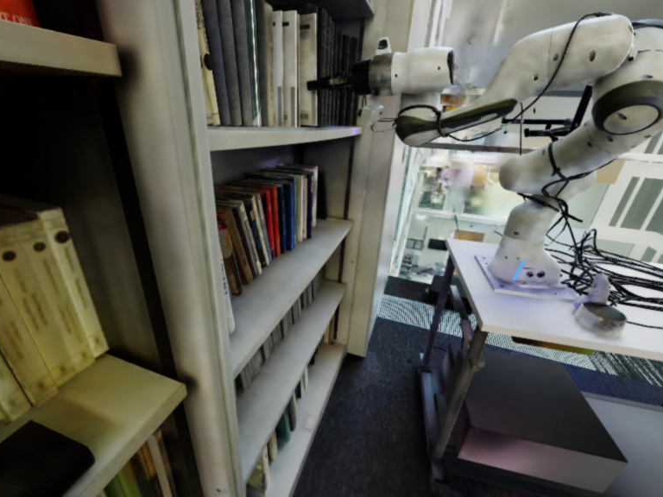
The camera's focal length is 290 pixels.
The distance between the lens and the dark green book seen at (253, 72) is 61.4 centimeters.
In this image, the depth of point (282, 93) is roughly 72.7 centimeters.
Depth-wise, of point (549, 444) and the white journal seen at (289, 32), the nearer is the white journal seen at (289, 32).
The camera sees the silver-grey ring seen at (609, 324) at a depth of 74.4 centimeters.
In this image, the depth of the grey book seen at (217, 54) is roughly 51.0 centimeters.
